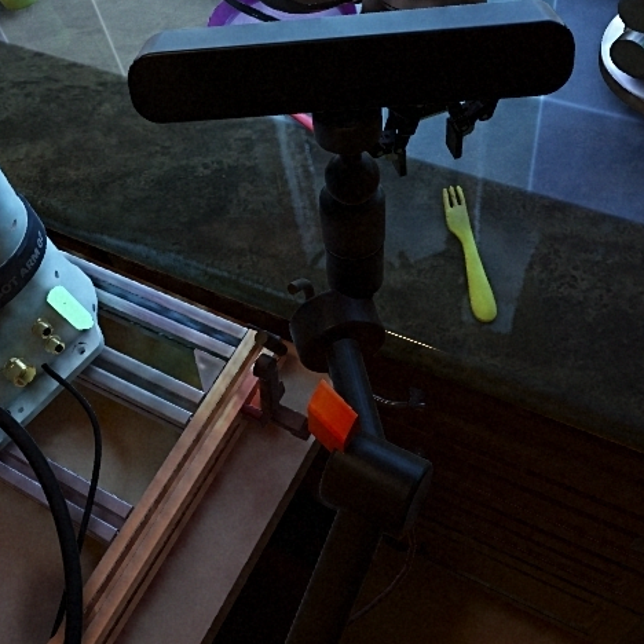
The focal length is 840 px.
1. What's the z-distance of the lime green plastic utensil at 474,266 from the camera? Answer in a sentence.
In this image, the depth of the lime green plastic utensil at 474,266 is roughly 0.812 m.
2. What's the z-distance of the short cylinder at 629,48 from the camera? Answer in a sentence.
In this image, the depth of the short cylinder at 629,48 is roughly 0.829 m.
3. What's the z-distance of point 413,359 from the camera? Answer in a sentence.
In this image, the depth of point 413,359 is roughly 0.790 m.
4. What's the z-distance of point 280,296 from the camera? Answer in a sentence.
In this image, the depth of point 280,296 is roughly 0.829 m.
5. What's the z-distance of point 150,134 from the camera? Answer in a sentence.
In this image, the depth of point 150,134 is roughly 0.957 m.
6. What's the z-distance of point 332,271 from the camera? Answer in a sentence.
In this image, the depth of point 332,271 is roughly 0.426 m.
7. If I drew a straight line from the lime green plastic utensil at 474,266 to the short cylinder at 629,48, how long would it be? Answer in a sentence.
Between the lime green plastic utensil at 474,266 and the short cylinder at 629,48, the distance is 0.265 m.
